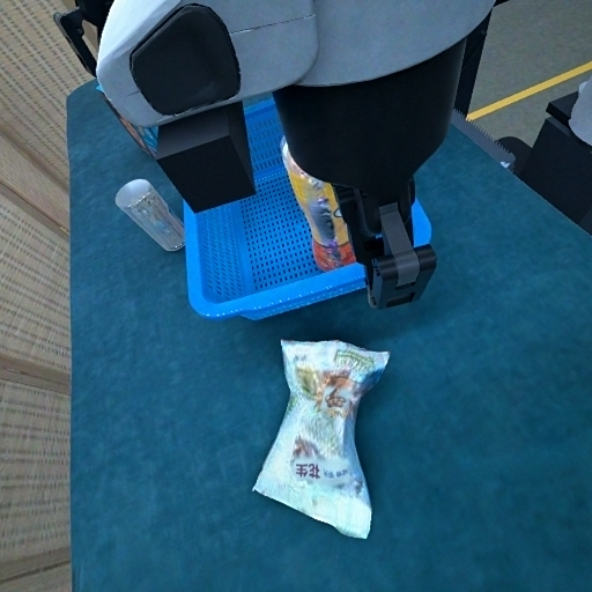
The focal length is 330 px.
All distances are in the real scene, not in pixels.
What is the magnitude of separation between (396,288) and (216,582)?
34.9 centimetres

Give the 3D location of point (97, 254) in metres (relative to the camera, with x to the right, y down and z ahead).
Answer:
(-0.359, -0.074, 0.589)

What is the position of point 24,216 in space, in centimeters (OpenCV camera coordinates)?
(-86.2, -25.2, 103.6)

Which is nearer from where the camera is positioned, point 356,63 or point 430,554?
point 356,63

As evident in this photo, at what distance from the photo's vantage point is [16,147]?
1.35m

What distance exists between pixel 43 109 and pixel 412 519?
173.4 cm

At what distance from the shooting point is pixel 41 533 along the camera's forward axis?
903mm

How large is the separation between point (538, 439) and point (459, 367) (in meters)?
0.09

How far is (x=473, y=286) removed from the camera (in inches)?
15.81

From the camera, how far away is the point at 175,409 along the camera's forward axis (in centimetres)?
41.4

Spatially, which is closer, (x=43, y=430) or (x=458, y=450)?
(x=458, y=450)

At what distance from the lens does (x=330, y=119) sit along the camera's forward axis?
0.12 metres

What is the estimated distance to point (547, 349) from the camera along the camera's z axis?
0.35 metres

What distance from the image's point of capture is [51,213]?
1173 millimetres

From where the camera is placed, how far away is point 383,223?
0.15 meters

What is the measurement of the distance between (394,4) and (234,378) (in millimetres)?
394

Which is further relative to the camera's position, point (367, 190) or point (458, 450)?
point (458, 450)
